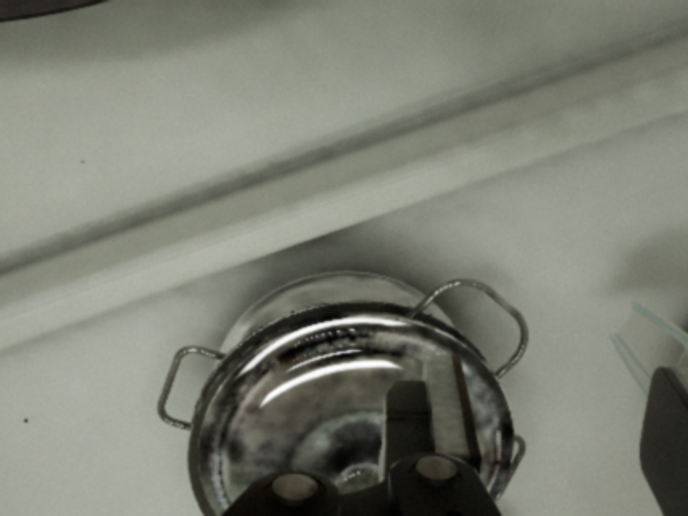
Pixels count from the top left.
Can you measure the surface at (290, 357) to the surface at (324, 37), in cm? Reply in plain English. Somewhere around 9.4 cm.
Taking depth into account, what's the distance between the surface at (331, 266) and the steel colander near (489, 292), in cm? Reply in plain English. Looks like 5.9 cm.
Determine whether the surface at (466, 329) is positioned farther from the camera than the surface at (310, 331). yep
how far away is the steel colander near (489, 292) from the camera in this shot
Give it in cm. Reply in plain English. It's roughly 26.3 cm from the lens.
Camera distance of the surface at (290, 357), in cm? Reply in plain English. It's about 25.4 cm away.
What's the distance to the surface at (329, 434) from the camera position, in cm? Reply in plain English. Roughly 26.1 cm from the viewpoint.
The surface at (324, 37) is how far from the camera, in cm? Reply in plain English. It's roughly 26.5 cm from the lens.
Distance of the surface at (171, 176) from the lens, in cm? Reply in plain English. Roughly 27.8 cm.
